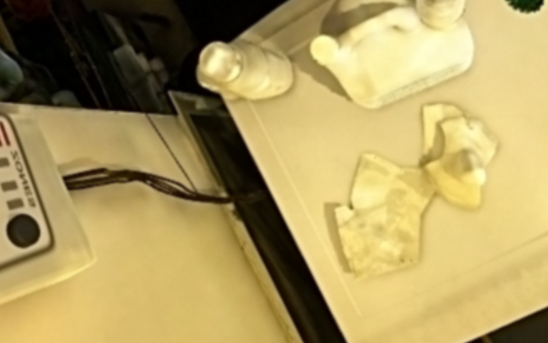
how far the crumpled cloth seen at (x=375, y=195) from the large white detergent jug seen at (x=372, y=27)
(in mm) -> It comes to 351 millimetres.
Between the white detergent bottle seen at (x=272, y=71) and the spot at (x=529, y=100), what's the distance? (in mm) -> Estimated: 433 millimetres.
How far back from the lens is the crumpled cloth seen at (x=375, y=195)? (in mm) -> It's roughly 972 millimetres from the lens.
